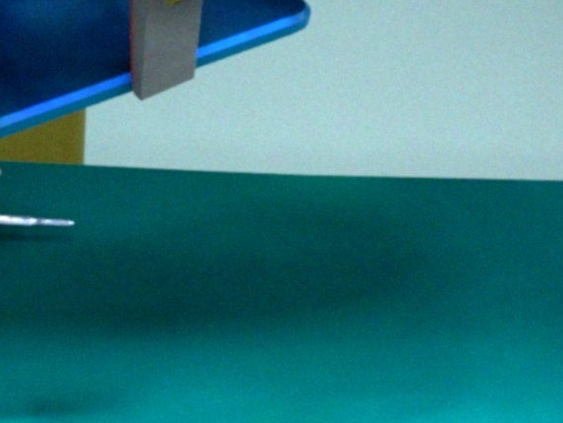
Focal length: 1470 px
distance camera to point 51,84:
50.8 cm.
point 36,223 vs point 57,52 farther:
Point 36,223.
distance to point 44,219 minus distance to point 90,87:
27.0 cm.
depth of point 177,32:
50.4 cm.
